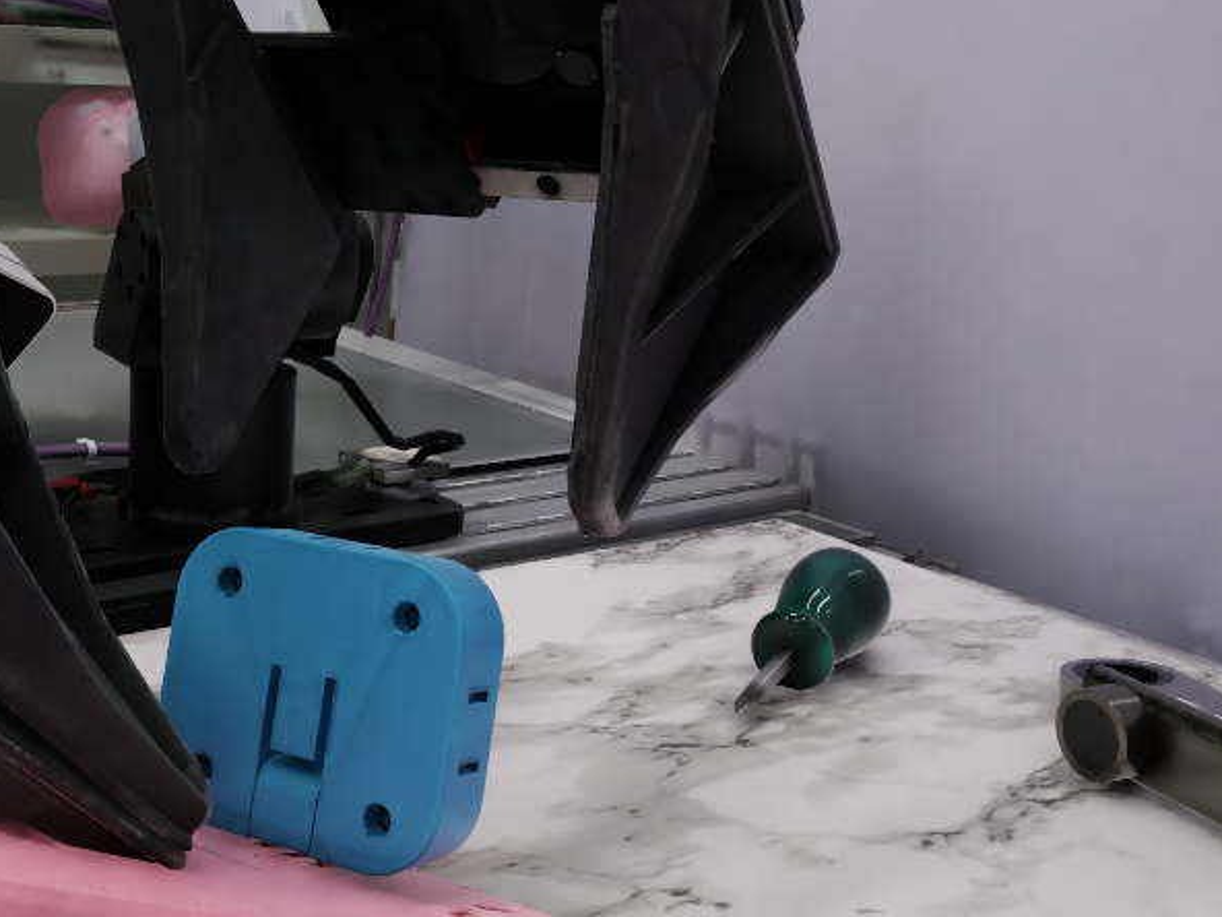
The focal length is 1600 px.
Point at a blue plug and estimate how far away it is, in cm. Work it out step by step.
Pixel: (389, 686)
Edge pixels: (304, 854), (354, 541)
Apparent size = √((354 − 304)² + (854 − 541)²) = 317 px
Physical size ≈ 5.7 cm
Depth = focal length × physical size / apparent size = 1600 × 5.7 / 317 = 28.8 cm
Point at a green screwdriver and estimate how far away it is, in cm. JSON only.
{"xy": [812, 608], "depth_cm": 50.0}
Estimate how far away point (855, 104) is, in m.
0.727
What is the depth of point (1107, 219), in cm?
62.6
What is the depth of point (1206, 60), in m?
0.593
